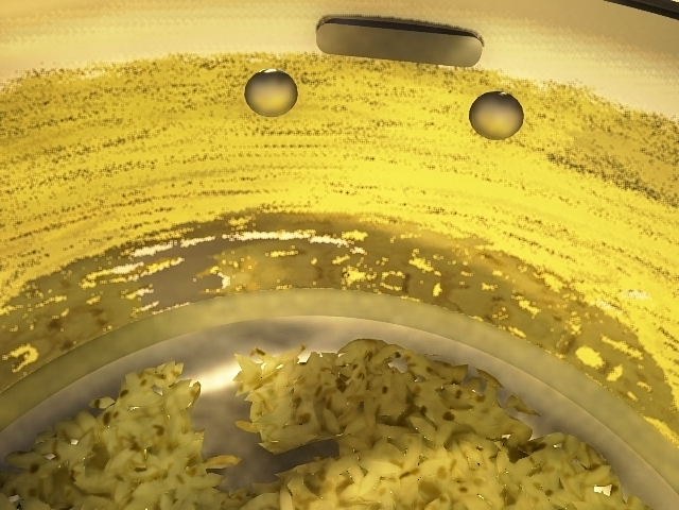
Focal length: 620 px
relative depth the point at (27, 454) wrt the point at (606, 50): 2.9 centimetres
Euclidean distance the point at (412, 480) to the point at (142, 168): 7.5 centimetres
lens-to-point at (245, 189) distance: 11.5 centimetres
